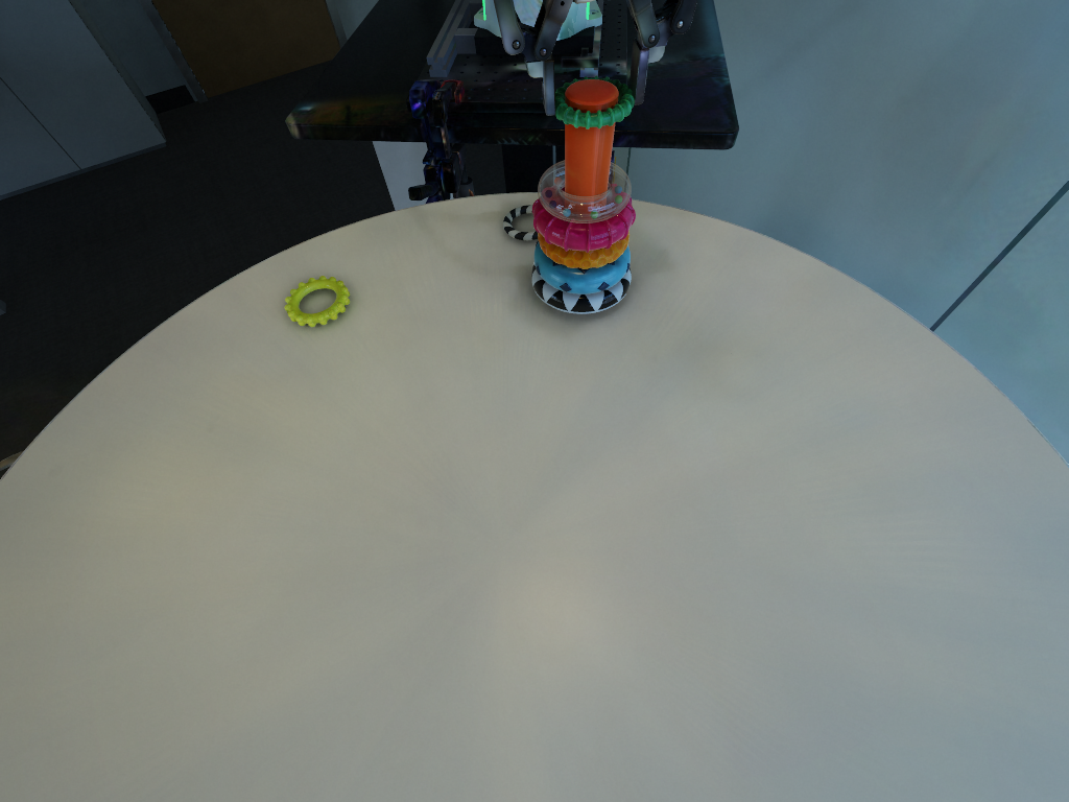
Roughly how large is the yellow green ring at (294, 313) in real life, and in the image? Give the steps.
Actual size ≈ 6.5 cm
Opposite edges: (288, 315), (345, 287)
Apparent size = √((345 - 288)² + (315 - 287)²) = 64 px
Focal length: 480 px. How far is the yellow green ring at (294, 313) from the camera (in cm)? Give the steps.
Distance = focal length · actual size / apparent size = 480 · 6.5 / 64 = 48.8 cm
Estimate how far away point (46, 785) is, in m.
0.306
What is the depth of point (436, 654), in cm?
33.5
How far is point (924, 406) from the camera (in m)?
0.421
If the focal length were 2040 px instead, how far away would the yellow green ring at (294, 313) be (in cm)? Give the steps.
Distance = focal length · actual size / apparent size = 2040 · 6.5 / 64 = 207.2 cm
